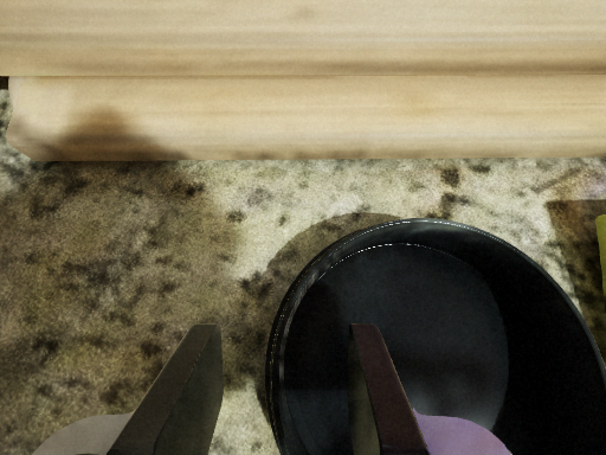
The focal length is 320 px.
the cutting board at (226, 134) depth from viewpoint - 12 cm
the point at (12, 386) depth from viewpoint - 11 cm
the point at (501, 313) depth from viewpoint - 11 cm
